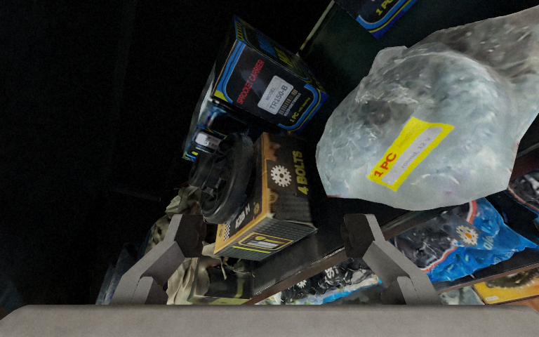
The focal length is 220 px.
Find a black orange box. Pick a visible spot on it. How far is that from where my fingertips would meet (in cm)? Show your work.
Where the fingertips would meet: pixel (273, 218), depth: about 12.8 cm
Black orange box: pixel (267, 198), depth: about 23.8 cm
Ahead = object depth - fingertip depth = 23.8 - 12.8 = 11.0 cm
Right of the fingertips: about -0.4 cm
Down from the fingertips: about 0.3 cm
Total distance = sqrt(ahead^2 + right^2 + down^2) = sqrt(11.0^2 + (-0.4)^2 + 0.3^2) = 11.0 cm
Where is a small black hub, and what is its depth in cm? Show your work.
Pixel: (222, 171)
Edge pixels: (208, 221), (230, 133)
Size in pixels = sqrt((230 - 208)^2 + (221 - 133)^2) = 91 px
Actual size: about 11.8 cm
Depth = focal length * actual size / size in pixels = 220 * 11.8 / 91 = 28.5 cm
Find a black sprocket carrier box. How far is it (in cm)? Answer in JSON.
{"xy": [279, 74], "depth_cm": 28.5}
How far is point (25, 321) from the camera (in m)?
0.076
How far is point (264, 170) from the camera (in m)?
0.263
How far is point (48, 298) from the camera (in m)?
0.543
